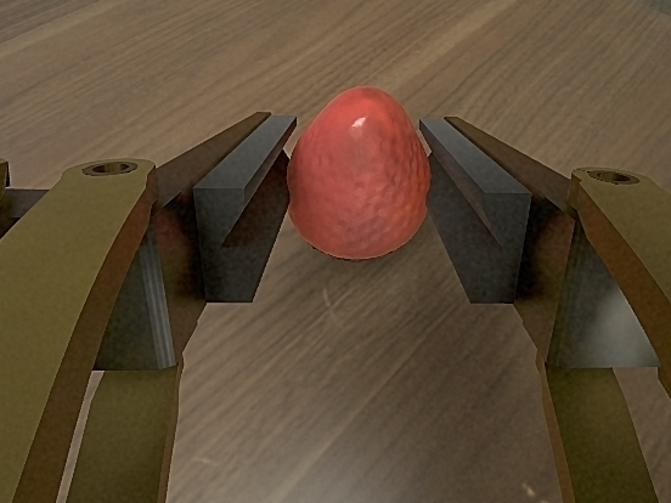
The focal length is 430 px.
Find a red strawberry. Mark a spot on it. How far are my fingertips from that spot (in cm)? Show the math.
Where the fingertips would meet: at (357, 148), depth ≈ 13.2 cm
Red strawberry: at (365, 171), depth ≈ 9.7 cm
Ahead = object depth - fingertip depth = 9.7 - 13.2 = -3.5 cm
Right of the fingertips ≈ 0.3 cm
Down from the fingertips ≈ 0.9 cm
Straight-line distance = sqrt(ahead^2 + right^2 + down^2) = sqrt((-3.5)^2 + 0.3^2 + 0.9^2) = 3.6 cm
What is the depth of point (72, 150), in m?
0.220
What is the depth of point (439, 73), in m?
0.263
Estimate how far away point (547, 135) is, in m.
0.242
